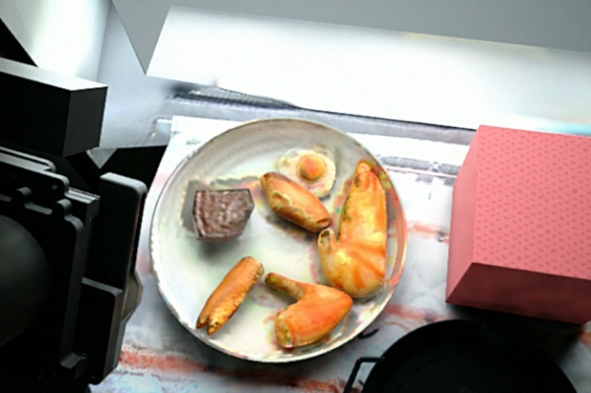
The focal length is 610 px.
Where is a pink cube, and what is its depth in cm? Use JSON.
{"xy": [548, 214], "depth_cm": 38.0}
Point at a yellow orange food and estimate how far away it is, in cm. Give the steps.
Position in the image: (356, 254)
Endpoints: (352, 178), (352, 297)
Apparent size = 297 - 178 = 119 px
Real size ~ 9.5 cm
Distance = focal length * real size / apparent size = 610 * 9.5 / 119 = 48.7 cm
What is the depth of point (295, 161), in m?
0.503
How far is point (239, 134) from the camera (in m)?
0.507
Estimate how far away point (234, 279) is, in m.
0.447
